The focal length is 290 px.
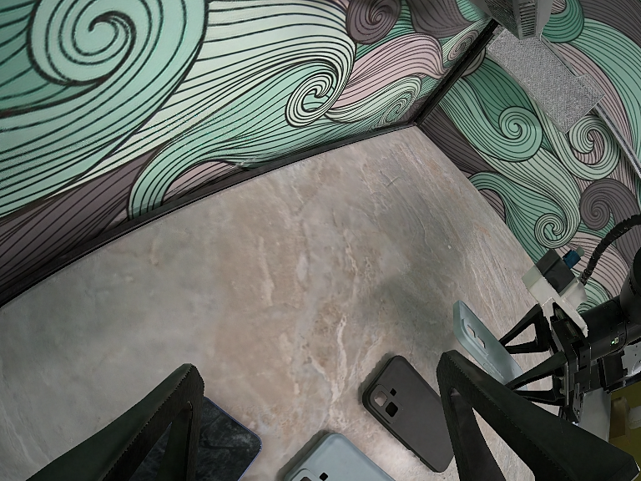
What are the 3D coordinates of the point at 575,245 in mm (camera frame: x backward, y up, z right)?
(-585, -13, 723)

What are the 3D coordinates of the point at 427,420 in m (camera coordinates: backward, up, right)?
(-0.256, -0.197, 0.118)

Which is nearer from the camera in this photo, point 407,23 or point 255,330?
point 255,330

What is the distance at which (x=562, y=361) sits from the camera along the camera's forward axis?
0.578ft

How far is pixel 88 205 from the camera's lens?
214 millimetres

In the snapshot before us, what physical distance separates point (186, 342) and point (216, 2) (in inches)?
11.03

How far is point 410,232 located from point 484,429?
0.317 metres

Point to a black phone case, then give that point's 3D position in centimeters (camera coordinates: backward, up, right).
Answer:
[436,452], at (-23.7, -23.3, 12.7)

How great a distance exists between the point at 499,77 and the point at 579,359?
2.250 ft

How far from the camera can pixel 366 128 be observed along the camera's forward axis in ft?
1.961

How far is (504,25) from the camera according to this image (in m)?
0.264

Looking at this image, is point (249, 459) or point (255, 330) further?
point (255, 330)

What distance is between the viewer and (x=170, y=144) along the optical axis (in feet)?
0.825

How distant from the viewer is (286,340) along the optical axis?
0.257 meters

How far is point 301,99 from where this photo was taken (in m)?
0.360

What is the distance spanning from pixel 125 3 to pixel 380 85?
45.3 centimetres

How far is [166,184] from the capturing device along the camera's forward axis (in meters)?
0.288

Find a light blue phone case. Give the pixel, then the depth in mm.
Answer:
(502, 360), 250 mm

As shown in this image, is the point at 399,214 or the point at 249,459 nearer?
the point at 249,459
